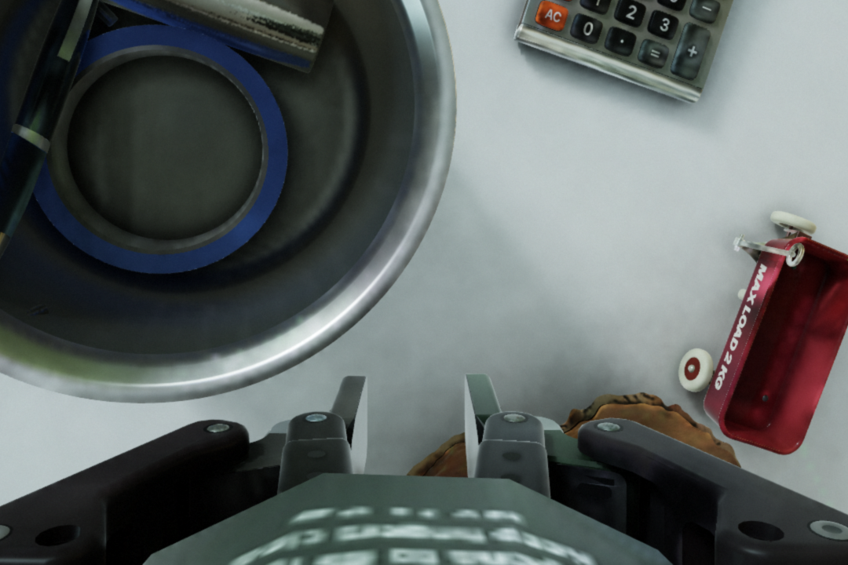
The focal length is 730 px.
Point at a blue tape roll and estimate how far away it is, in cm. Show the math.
Location: (71, 216)
Opposite edges: (128, 269), (212, 38)
Span in pixels = sqrt((212 - 128)**2 + (269 - 38)**2) = 246 px
Physical span ~ 9.4 cm
Distance = focal length * physical span / span in pixels = 730 * 9.4 / 246 = 27.9 cm
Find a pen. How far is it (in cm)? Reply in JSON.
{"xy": [20, 177], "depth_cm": 22.8}
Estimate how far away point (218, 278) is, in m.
0.307
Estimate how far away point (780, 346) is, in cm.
36.4
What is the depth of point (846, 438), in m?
0.408
